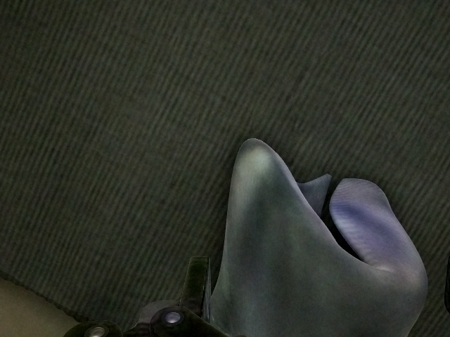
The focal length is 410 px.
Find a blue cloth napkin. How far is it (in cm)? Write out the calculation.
Pixel: (273, 261)
Edges: (225, 234), (425, 269)
Apparent span = sqrt((425 - 225)^2 + (269 - 234)^2) = 203 px
Actual span ≈ 8.0 cm
Distance from the camera = focal length * actual span / apparent span = 410 * 8.0 / 203 = 16.2 cm
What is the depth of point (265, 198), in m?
0.164
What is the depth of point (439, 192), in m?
0.195
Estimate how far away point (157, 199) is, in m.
0.196
